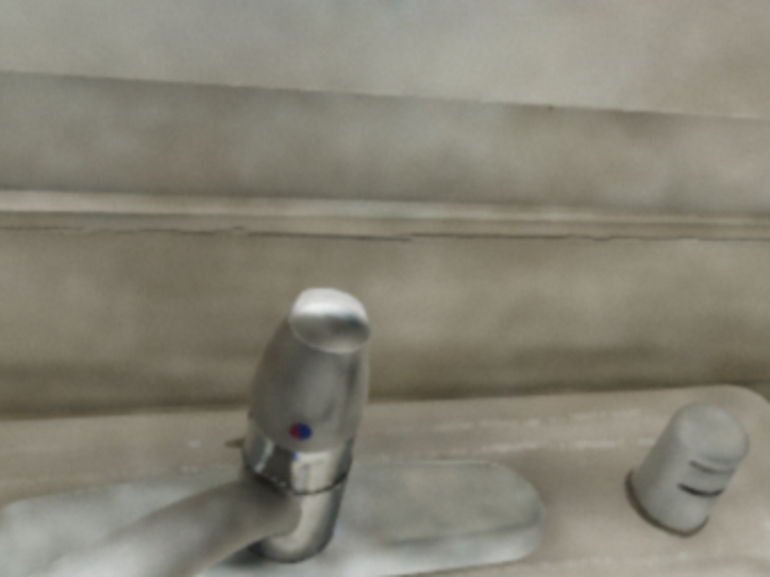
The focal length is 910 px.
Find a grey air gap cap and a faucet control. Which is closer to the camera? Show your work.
Grey air gap cap: pixel (673, 484), depth: about 43.8 cm
Faucet control: pixel (323, 339), depth: about 22.6 cm
Compare the depths: 22.6 < 43.8
Closer: faucet control
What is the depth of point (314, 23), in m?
0.355
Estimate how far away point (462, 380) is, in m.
0.516
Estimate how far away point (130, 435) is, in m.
0.419
